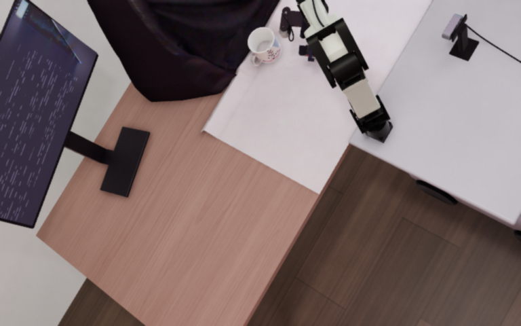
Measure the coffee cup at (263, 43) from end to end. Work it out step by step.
Actual size ≈ 10.8 cm
Opposite edges: (260, 27), (267, 63)
Apparent size = √((267 - 260)² + (63 - 27)²) = 37 px
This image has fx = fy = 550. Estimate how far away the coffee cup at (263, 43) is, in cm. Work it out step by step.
Distance = focal length · actual size / apparent size = 550 · 10.8 / 37 = 160.5 cm
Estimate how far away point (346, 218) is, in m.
2.221
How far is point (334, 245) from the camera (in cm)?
220.7
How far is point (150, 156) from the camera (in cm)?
174.8
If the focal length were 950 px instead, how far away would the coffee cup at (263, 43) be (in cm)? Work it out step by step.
Distance = focal length · actual size / apparent size = 950 · 10.8 / 37 = 277.3 cm
